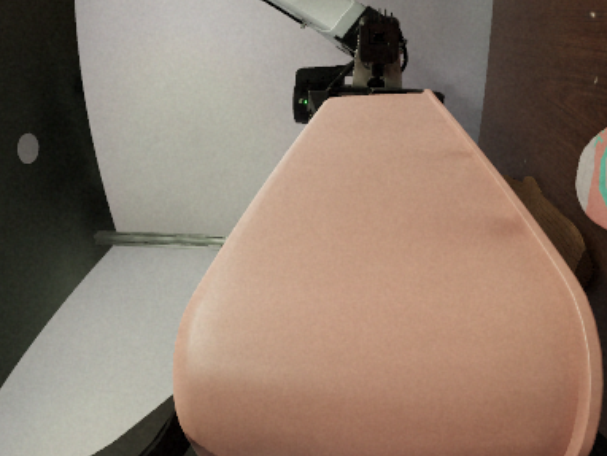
Between the spot at x=493, y=388 and the spot at x=107, y=151, which is at greater depth?
Answer:
The spot at x=107, y=151
need distance the spot at x=493, y=388 to the pink compartment box at pixel x=394, y=390
Answer:
0.7 inches
is the spot at x=264, y=145 more distant from the lens than the pink compartment box at pixel x=394, y=390
Answer:
Yes
